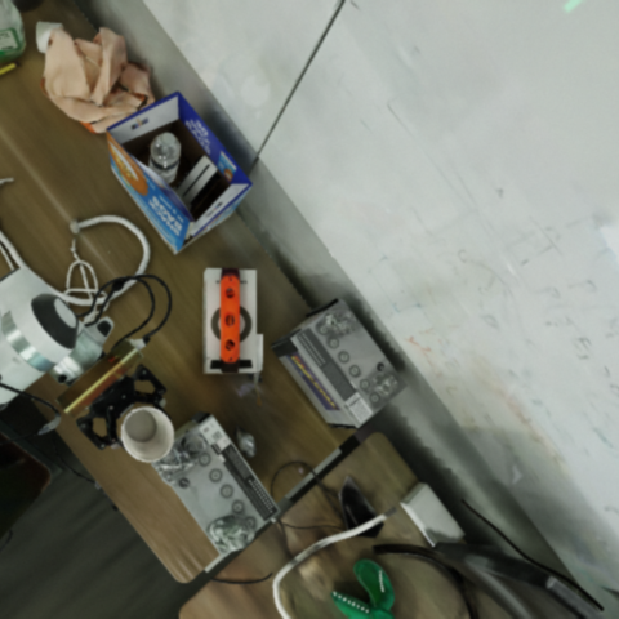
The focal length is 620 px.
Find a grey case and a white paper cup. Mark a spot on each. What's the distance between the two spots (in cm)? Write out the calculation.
Grey case: pixel (346, 384), depth ≈ 125.4 cm
White paper cup: pixel (145, 439), depth ≈ 111.1 cm
Difference in the image plane ≈ 38.2 cm
Depth difference = 125.4 - 111.1 = 14.3 cm
Straight-line distance = sqrt(difference in the image plane^2 + depth difference^2) = sqrt(38.2^2 + 14.3^2) = 40.8 cm
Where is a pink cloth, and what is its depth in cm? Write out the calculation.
Location: (111, 79)
Edge pixels: (57, 105), (126, 45)
Apparent size = sqrt((126 - 57)^2 + (105 - 45)^2) = 91 px
Physical size ≈ 20.3 cm
Distance from the camera = focal length * physical size / apparent size = 620 * 20.3 / 91 = 138.3 cm
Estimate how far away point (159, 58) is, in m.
1.35
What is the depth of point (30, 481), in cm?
108.8
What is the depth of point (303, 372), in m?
1.33
